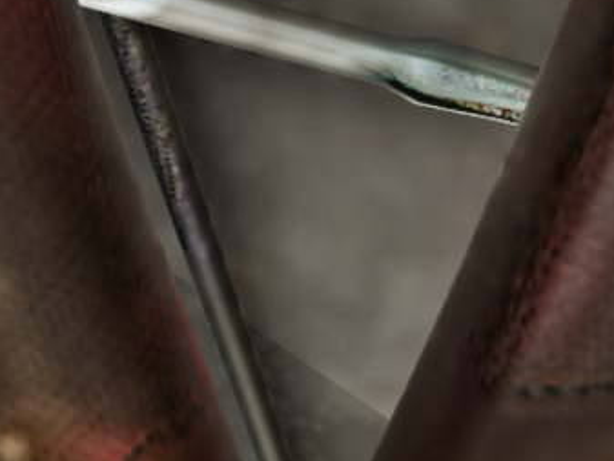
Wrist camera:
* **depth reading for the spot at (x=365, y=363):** 16.9 cm.
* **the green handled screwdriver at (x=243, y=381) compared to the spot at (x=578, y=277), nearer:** The spot at (x=578, y=277).
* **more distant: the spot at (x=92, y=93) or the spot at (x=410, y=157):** The spot at (x=410, y=157).
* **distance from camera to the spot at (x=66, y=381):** 6.5 cm.
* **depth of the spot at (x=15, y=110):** 5.8 cm.
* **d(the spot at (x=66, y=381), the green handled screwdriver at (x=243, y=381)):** 9.7 cm.
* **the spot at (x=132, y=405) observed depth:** 6.7 cm.
